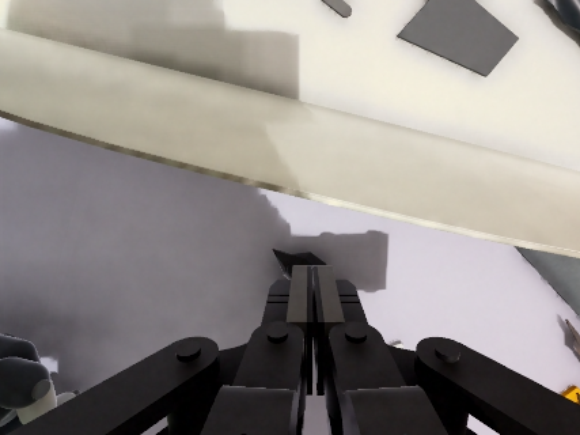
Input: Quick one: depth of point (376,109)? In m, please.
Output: Point (376,109) lies at roughly 0.120 meters from the camera.
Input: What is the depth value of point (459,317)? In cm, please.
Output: Measured from the camera, point (459,317) is 14.4 centimeters away.
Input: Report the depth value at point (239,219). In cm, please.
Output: Point (239,219) lies at roughly 13.5 centimeters from the camera.
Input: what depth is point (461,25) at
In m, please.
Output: Point (461,25) lies at roughly 0.109 meters from the camera.
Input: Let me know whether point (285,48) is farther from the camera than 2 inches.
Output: Yep
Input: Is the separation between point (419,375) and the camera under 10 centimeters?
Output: Yep
